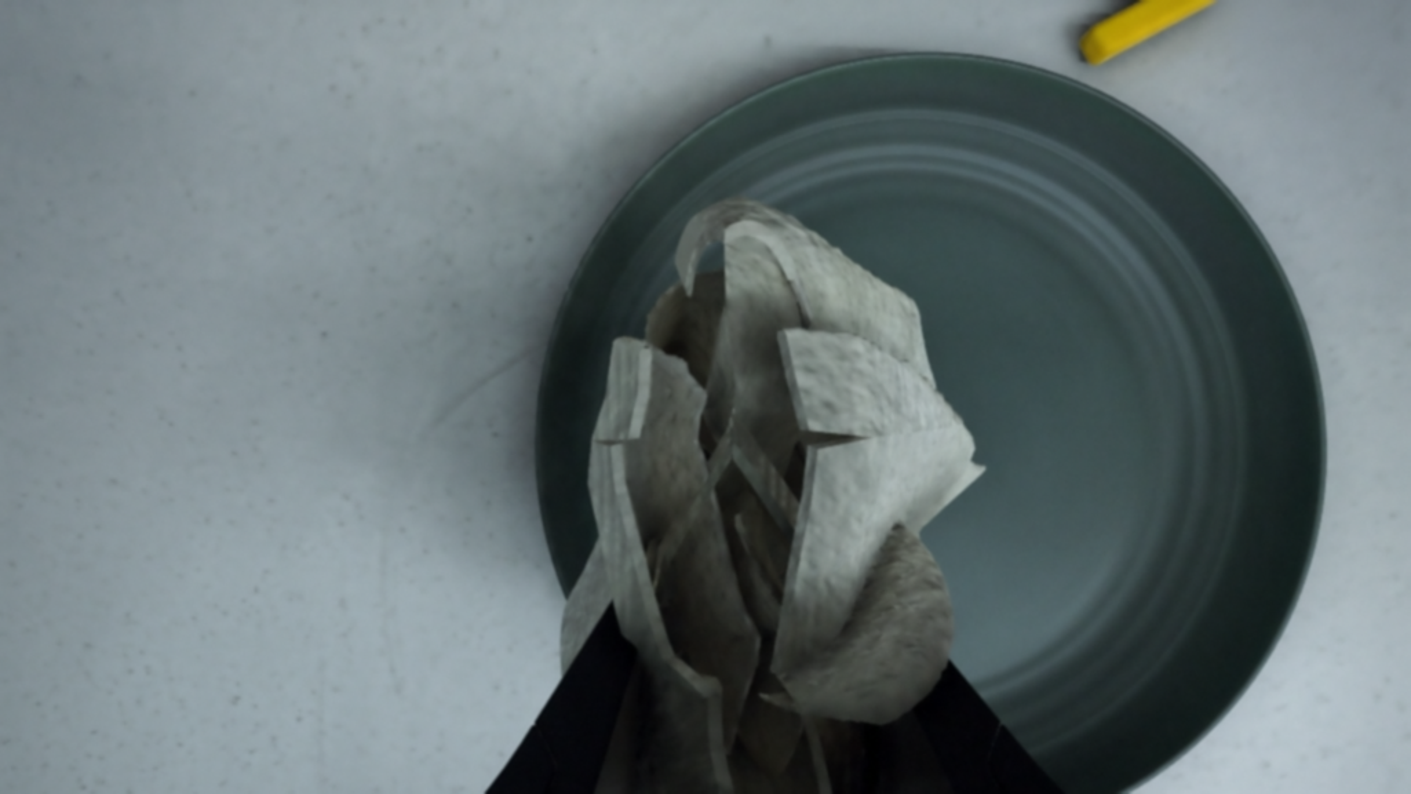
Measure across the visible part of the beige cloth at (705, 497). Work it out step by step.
Actual size ≈ 5.2 cm
Opposite edges: (588, 476), (918, 537)
Apparent size = √((918 − 588)² + (537 − 476)²) = 336 px
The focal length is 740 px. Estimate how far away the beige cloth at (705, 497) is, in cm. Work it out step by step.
Distance = focal length × actual size ÷ apparent size = 740 × 5.2 ÷ 336 = 11.5 cm
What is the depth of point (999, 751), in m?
0.094
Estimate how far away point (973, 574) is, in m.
0.264
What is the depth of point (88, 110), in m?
0.276
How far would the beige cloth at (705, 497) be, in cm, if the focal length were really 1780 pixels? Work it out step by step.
Distance = focal length × actual size ÷ apparent size = 1780 × 5.2 ÷ 336 = 27.5 cm
